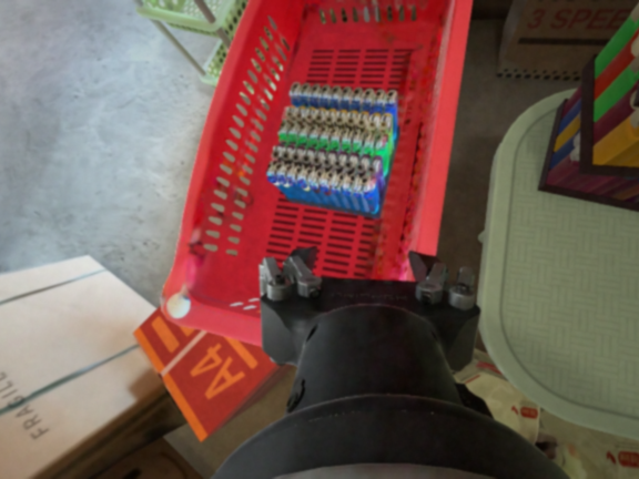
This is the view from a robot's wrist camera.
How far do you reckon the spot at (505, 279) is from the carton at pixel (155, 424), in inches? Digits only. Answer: 35.9
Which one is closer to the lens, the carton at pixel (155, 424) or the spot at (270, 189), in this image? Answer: spot at (270, 189)
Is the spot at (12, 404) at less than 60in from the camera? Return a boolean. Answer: true
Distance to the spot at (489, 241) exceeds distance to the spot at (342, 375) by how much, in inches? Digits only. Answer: 11.3
